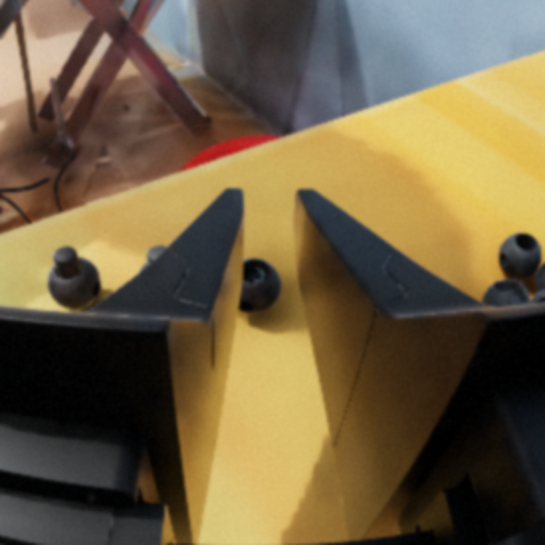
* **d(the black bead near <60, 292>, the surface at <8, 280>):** 3 cm
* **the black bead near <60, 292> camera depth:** 14 cm
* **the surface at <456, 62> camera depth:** 59 cm
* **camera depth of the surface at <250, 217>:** 19 cm
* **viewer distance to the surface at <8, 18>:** 76 cm
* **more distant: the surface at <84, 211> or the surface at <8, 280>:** The surface at <84, 211>
